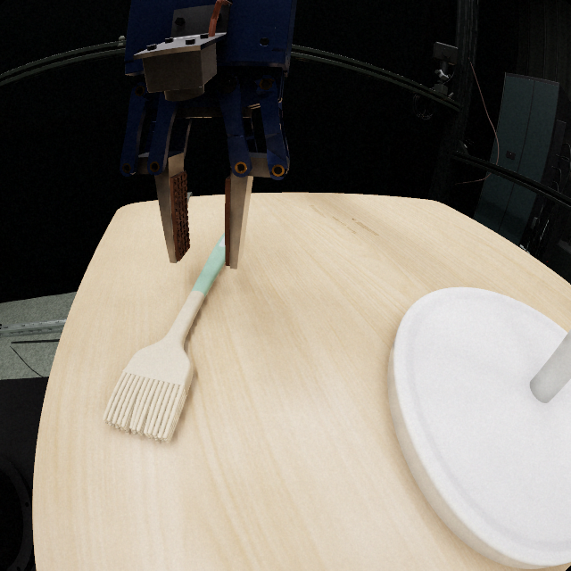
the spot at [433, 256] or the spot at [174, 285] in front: spot at [174, 285]
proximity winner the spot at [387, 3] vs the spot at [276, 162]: spot at [276, 162]
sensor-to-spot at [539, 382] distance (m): 0.102
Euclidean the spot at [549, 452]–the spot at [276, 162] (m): 0.203
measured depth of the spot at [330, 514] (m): 0.073
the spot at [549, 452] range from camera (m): 0.073
